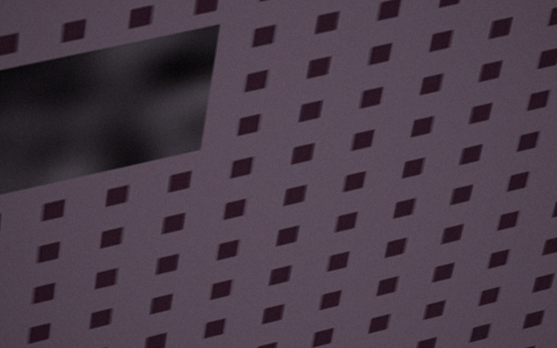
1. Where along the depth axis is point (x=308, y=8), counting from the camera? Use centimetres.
approximately 54.4 cm
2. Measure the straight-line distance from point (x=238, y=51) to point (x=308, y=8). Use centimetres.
approximately 2.3 cm
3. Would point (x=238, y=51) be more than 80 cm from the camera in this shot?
nope
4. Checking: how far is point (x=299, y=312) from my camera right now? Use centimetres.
approximately 60.1 cm
